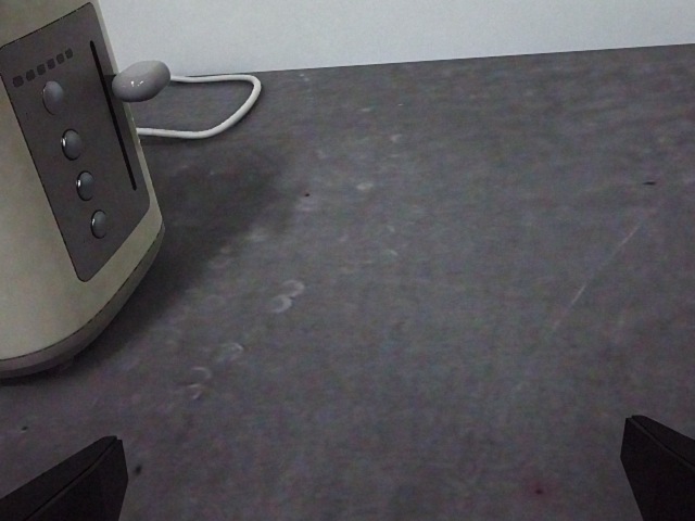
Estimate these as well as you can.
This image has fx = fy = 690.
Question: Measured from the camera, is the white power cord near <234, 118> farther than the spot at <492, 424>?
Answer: yep

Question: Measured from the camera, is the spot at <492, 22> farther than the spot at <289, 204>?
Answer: yep

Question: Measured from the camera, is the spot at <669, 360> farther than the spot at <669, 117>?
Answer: nope

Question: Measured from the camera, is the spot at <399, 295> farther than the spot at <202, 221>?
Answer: nope

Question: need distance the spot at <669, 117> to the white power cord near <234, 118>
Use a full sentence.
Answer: Going straight from the spot at <669, 117> to the white power cord near <234, 118> covers 34.8 cm.

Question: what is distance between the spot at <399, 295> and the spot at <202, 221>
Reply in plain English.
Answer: Straight-line distance, the spot at <399, 295> to the spot at <202, 221>: 15.9 cm.

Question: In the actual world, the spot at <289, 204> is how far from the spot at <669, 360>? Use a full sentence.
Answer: The spot at <289, 204> and the spot at <669, 360> are 25.4 cm apart.

